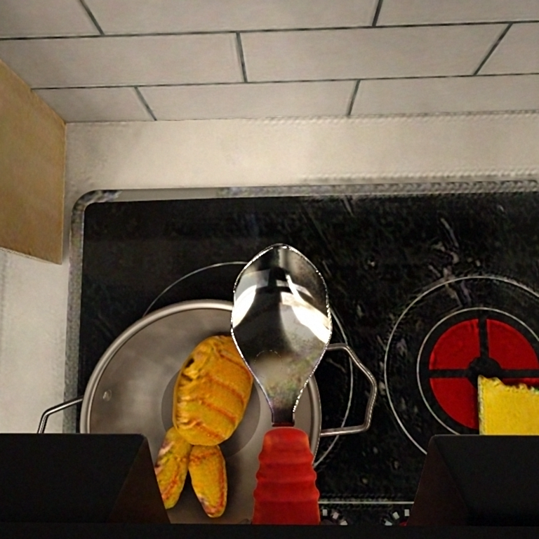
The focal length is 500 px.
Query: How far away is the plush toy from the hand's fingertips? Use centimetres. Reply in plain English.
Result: I estimate 7.4 centimeters.
